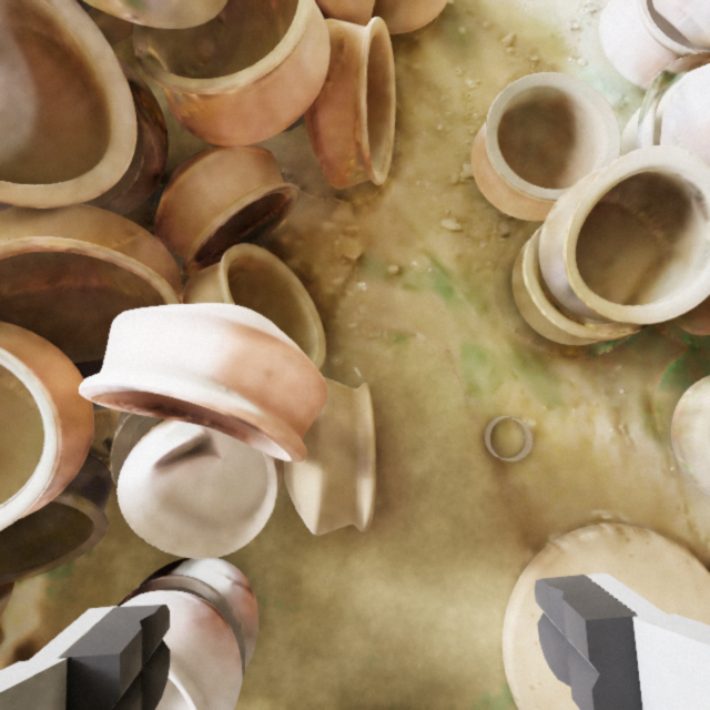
(1) Seen from the camera, which is farther off, the clay pot at pixel (260,377) or pixel (282,270)?
a: the clay pot at pixel (260,377)
b: pixel (282,270)
Solution: b: pixel (282,270)
(2) how far away is pixel (22,372) from the camera in this shot
a: 209 mm
b: 91 mm
c: 138 mm
Solution: a: 209 mm
(3) How much is the distance from the small beige pot at pixel (598,250) to the clay pot at pixel (260,377)?
a: 195 mm
b: 349 mm
c: 109 mm
Solution: b: 349 mm
